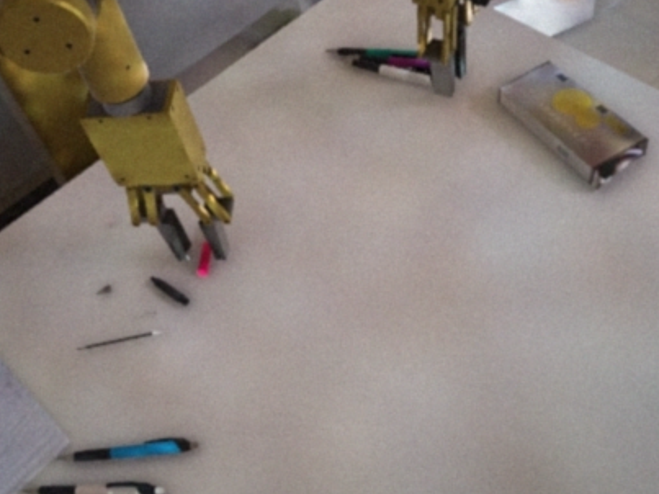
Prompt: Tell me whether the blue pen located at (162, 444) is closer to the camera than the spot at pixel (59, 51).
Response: no

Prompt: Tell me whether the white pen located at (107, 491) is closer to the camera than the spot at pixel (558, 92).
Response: yes

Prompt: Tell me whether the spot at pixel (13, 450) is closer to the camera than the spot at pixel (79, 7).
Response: no

